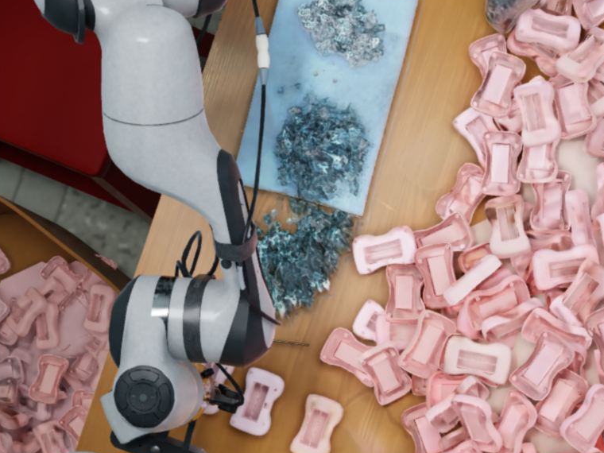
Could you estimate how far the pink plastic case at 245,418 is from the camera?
7 feet
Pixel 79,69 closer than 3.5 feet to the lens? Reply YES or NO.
NO
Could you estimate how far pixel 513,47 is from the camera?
7 feet
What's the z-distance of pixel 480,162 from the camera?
7 feet
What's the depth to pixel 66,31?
5 feet
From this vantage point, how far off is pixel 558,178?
7 feet
